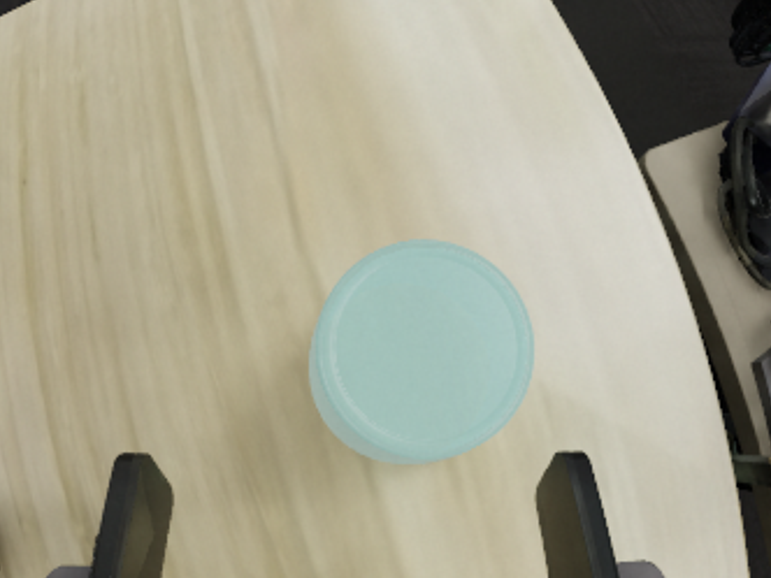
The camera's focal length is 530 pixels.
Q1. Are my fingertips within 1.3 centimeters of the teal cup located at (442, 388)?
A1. No.

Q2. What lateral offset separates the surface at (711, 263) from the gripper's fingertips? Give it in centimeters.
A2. For the surface at (711, 263): 25.1 centimeters right.

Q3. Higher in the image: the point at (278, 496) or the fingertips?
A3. In the image, the fingertips appear higher than the point at (278, 496).

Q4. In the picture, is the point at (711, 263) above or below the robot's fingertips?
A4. In the picture, the point at (711, 263) is above the robot's fingertips.

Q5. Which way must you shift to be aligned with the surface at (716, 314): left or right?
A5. Right.

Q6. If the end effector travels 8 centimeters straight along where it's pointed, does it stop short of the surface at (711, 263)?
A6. Yes.

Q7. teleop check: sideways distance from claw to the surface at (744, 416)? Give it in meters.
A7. 0.278 meters right or so.

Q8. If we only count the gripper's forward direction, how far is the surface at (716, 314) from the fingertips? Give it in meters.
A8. 0.155 meters more.

